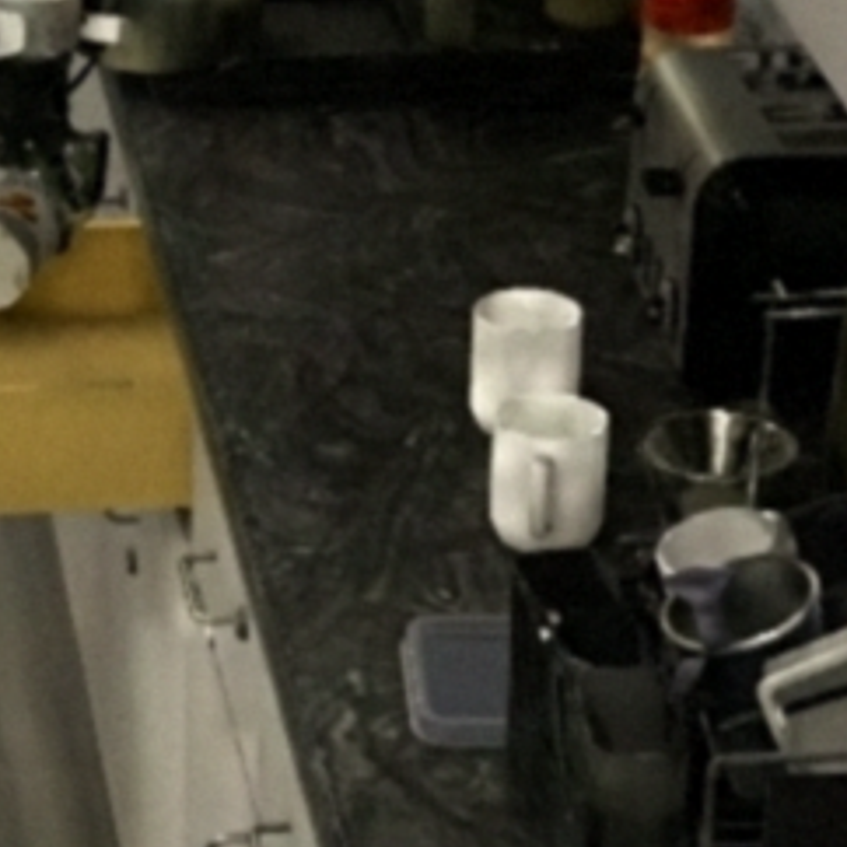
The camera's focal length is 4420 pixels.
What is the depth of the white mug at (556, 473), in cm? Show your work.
True span ≈ 7.7 cm
Endpoints: (490, 469), (605, 477)
Span in the image = √((605 − 490)² + (477 − 469)²) = 115 px
Depth = focal length × true span ÷ span in the image = 4420 × 7.7 ÷ 115 = 295.9 cm
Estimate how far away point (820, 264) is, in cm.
319.0
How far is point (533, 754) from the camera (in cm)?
268.8
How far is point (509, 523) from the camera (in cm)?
303.2
